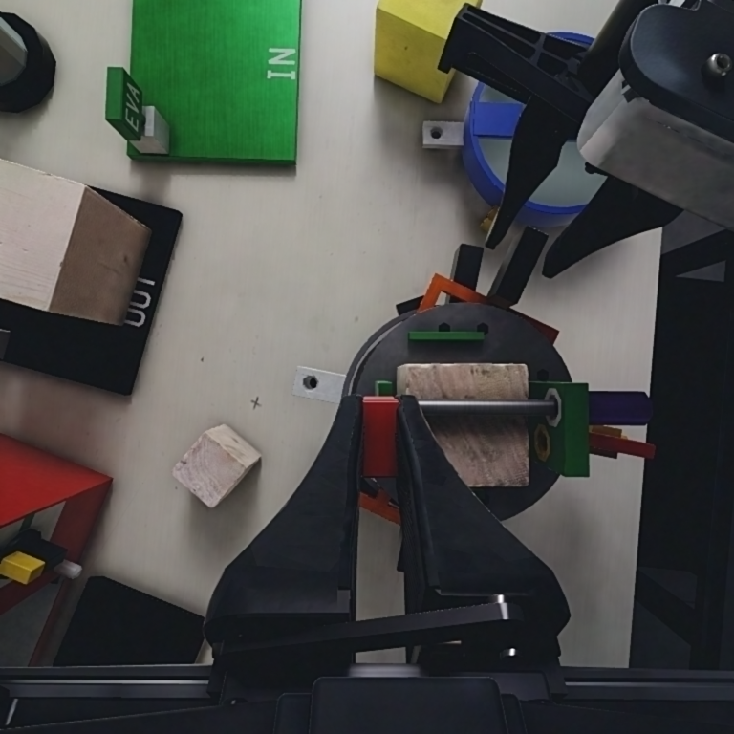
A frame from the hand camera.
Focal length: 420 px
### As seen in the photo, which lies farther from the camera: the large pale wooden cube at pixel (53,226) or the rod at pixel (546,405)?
In terms of distance to the camera, between the large pale wooden cube at pixel (53,226) and the rod at pixel (546,405) the larger belongs to the large pale wooden cube.

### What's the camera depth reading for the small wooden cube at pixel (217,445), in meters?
The distance from the camera to the small wooden cube at pixel (217,445) is 0.290 metres.

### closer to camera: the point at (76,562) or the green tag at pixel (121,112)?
Depth-wise, of the point at (76,562) and the green tag at pixel (121,112), the nearer is the green tag at pixel (121,112).

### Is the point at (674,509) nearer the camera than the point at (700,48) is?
no

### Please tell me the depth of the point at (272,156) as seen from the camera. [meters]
The camera depth at the point at (272,156) is 0.326 metres.

